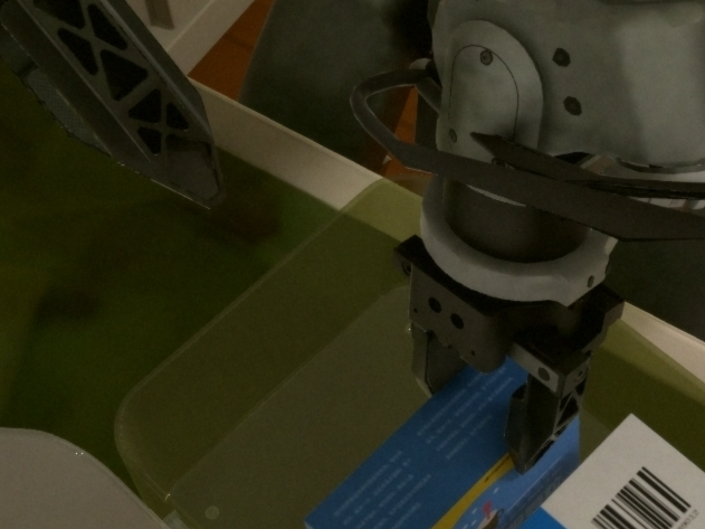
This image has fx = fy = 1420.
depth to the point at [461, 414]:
526 mm
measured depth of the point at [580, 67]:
375 mm
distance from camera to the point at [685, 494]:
520 mm
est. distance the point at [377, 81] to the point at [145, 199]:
286 mm
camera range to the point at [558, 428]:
493 mm
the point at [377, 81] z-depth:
433 mm
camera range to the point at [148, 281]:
671 mm
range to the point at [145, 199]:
696 mm
